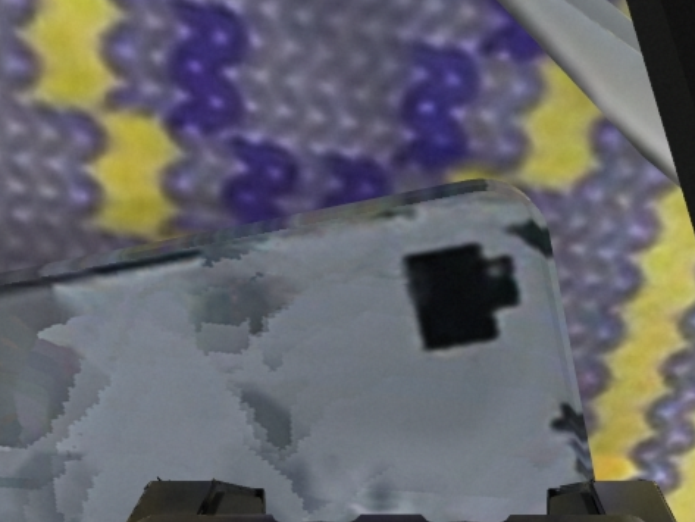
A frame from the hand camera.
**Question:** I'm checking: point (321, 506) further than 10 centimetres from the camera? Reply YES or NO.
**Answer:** YES

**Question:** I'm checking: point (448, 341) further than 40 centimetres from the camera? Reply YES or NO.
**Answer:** NO

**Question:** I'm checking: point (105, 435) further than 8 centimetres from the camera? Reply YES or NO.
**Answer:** YES

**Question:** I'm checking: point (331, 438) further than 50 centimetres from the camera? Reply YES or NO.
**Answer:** NO

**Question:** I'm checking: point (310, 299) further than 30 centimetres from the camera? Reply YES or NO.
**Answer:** NO

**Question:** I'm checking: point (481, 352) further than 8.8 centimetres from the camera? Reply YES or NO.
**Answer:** YES

